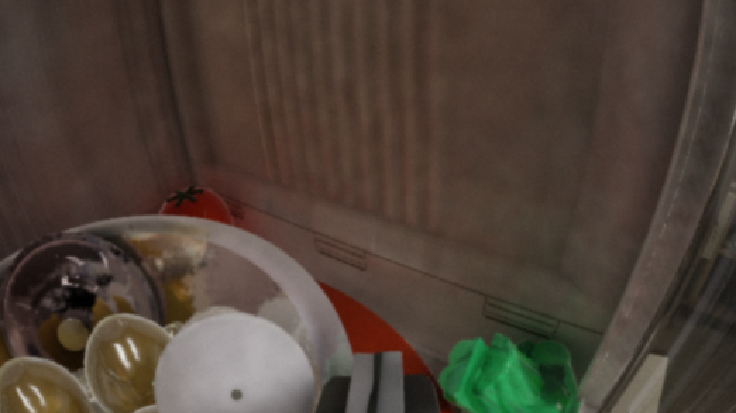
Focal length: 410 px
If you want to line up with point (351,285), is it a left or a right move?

Left

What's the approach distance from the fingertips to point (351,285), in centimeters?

About 12.7 cm

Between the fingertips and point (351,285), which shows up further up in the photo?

Point (351,285)

